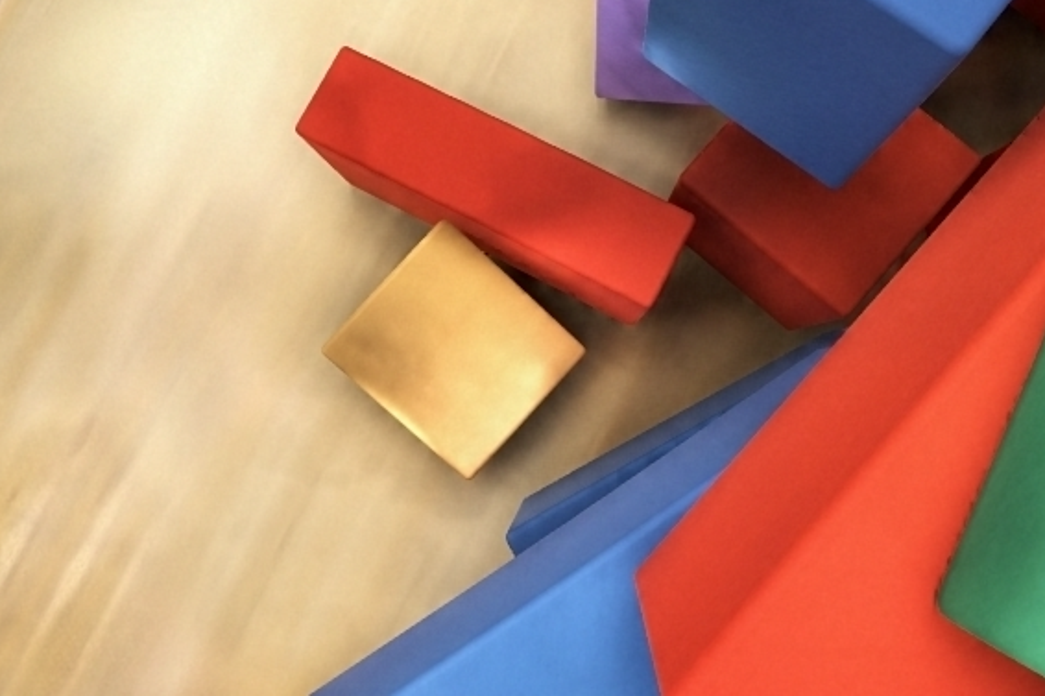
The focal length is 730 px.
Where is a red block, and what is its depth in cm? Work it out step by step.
Position in the image: (464, 180)
Edge pixels: (314, 96), (667, 273)
Size in pixels = sqrt((667 - 314)**2 + (273 - 96)**2) = 395 px
Actual size ~ 7.1 cm
Distance = focal length * actual size / size in pixels = 730 * 7.1 / 395 = 13.1 cm
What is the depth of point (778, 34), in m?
0.081
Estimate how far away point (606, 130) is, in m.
0.166
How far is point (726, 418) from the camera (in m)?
0.116
